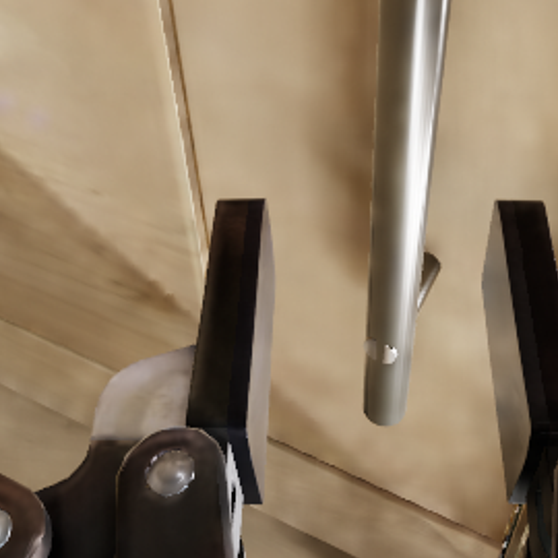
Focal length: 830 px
Of the point at (166, 325) and the point at (96, 149), which one is farther from the camera? point at (166, 325)
Which of these two is further from the camera: the point at (387, 67), the point at (36, 81)? point at (36, 81)
Depth estimate for the point at (162, 528), please. I need it in inches. Leave out the unit. 3.5
Depth of the point at (513, 38) from the viewer (inches)? Leave out the unit. 6.4
How far are the point at (513, 38) and the point at (387, 67) from each other (inches)? Leave out the unit. 1.4
